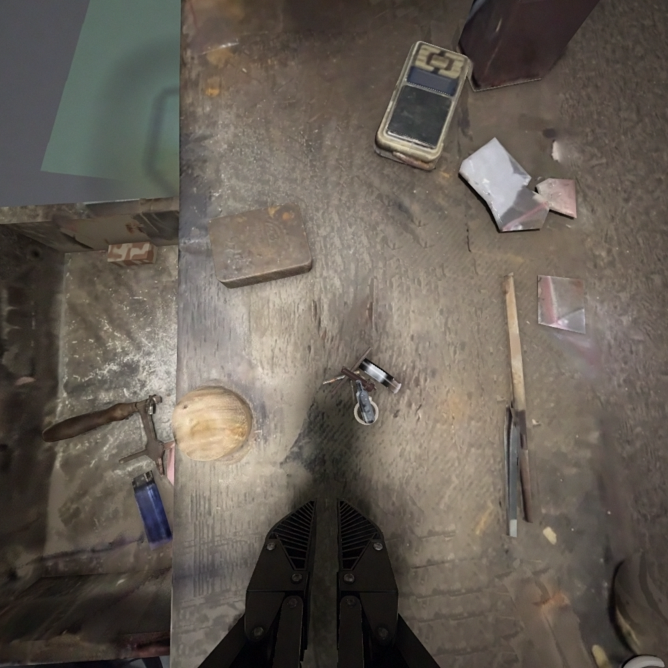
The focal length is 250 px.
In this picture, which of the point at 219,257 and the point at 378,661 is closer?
the point at 378,661

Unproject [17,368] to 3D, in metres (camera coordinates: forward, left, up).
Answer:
(0.298, 0.378, -0.041)

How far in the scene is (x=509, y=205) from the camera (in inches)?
9.27

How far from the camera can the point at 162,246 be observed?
1.180ft

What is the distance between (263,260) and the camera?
22.1 cm

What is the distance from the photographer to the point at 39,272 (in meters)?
0.33

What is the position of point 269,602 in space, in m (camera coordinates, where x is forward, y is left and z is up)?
(0.097, 0.025, -0.104)

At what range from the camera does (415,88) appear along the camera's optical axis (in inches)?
9.54

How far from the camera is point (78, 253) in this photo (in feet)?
1.18

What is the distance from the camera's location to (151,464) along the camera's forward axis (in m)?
0.32

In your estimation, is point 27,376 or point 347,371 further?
point 27,376

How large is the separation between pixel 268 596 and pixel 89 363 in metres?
0.39

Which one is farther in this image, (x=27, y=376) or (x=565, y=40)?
(x=27, y=376)

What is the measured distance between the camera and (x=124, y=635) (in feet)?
0.79

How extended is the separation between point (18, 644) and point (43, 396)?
0.24 m

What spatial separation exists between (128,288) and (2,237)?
12.5cm

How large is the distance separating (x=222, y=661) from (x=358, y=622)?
0.150ft
